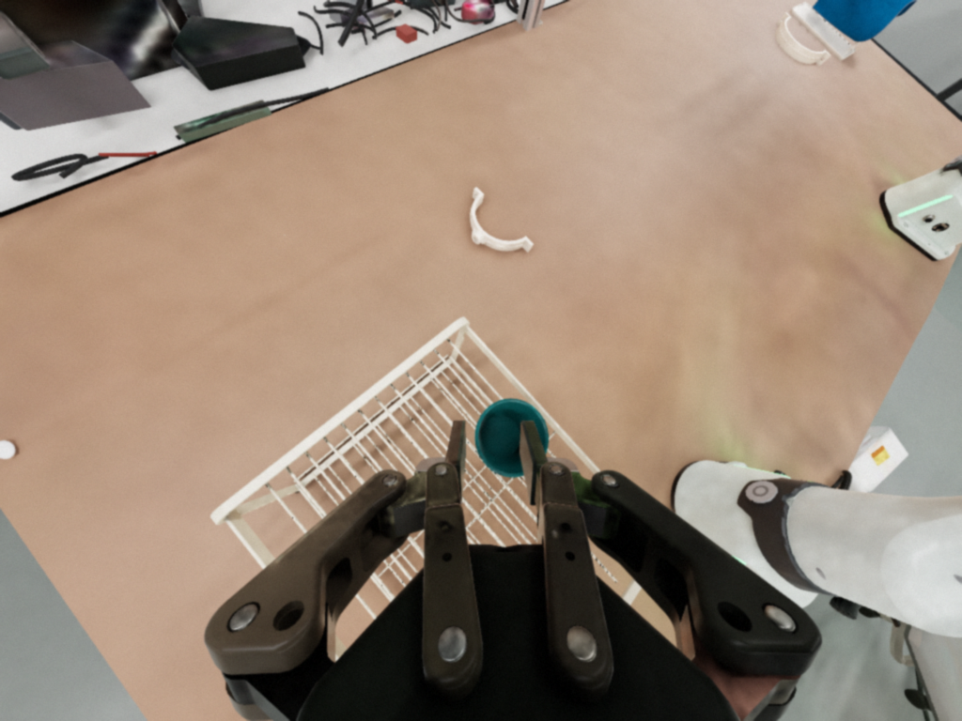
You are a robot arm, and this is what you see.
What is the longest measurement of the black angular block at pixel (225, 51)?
188 mm

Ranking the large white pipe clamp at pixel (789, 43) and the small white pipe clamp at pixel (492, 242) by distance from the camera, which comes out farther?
the large white pipe clamp

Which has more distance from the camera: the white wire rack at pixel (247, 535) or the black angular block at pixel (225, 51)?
the black angular block

